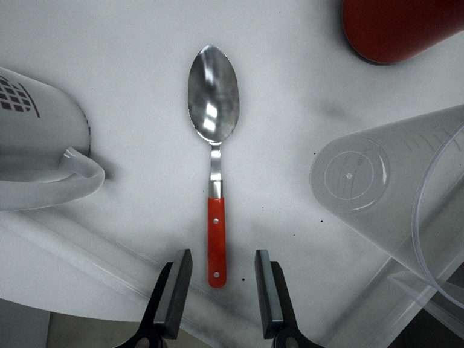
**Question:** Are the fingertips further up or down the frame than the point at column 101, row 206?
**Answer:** Down

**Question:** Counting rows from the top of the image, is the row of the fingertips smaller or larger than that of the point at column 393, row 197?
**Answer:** Larger

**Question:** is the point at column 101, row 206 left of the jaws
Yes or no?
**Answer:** Yes

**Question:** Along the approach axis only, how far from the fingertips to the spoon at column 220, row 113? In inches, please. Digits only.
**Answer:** 2.7

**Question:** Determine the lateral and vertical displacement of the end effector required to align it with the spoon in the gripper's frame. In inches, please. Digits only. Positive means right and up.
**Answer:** [-0.2, +3.1]

